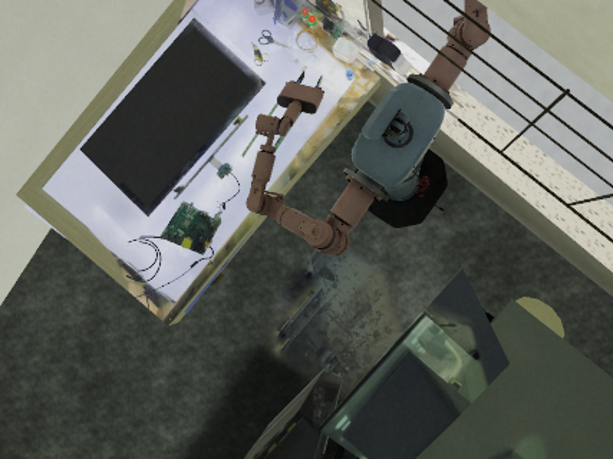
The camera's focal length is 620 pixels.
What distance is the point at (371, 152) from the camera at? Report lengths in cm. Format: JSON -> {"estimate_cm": 185}
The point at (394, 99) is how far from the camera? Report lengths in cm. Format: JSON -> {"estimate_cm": 168}
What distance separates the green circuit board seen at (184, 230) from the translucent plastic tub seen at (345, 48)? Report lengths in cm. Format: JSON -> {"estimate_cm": 94}
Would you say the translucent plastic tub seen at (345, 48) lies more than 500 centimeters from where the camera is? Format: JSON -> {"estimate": false}
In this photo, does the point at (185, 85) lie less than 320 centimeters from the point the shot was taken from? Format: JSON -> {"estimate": true}
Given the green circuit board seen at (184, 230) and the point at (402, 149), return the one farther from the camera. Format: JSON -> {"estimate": "green circuit board seen at (184, 230)"}
